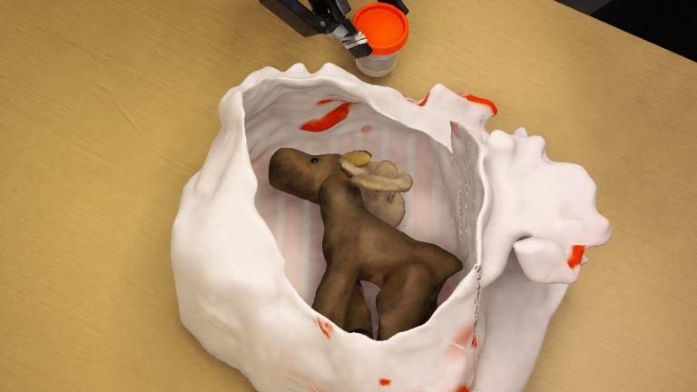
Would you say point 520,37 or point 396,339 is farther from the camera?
Point 520,37.
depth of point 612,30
1.44m.
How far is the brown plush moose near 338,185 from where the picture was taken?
1.27m.
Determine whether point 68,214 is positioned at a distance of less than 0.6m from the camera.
No.
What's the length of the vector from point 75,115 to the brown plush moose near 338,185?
0.26m.
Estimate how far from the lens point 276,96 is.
1.26m.
